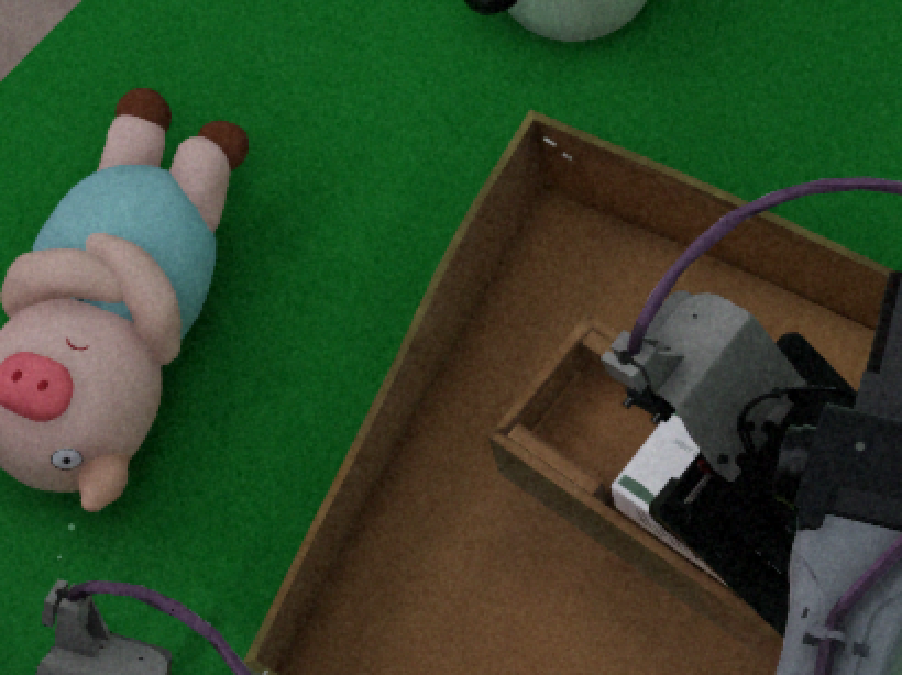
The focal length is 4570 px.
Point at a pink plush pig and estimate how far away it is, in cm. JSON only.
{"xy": [135, 267], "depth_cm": 235.8}
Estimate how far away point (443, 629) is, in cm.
234.0
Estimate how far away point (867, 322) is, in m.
2.394
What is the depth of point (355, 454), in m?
2.310
